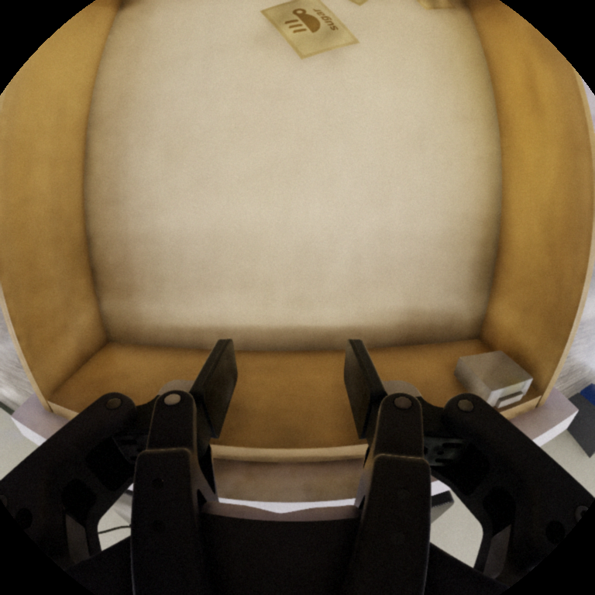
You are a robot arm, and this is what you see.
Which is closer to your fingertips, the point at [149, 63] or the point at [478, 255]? the point at [478, 255]
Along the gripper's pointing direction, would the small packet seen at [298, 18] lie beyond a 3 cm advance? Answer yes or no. yes
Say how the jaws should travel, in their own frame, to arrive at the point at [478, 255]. right: 13.5 cm, up: 4.3 cm, forward: 5.3 cm
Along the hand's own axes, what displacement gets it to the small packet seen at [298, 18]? right: 0.4 cm, up: 20.3 cm, forward: 4.4 cm
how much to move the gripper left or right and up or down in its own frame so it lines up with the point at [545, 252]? right: 15.7 cm, up: 5.5 cm
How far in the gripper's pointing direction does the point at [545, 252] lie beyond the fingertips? ~0.7 cm
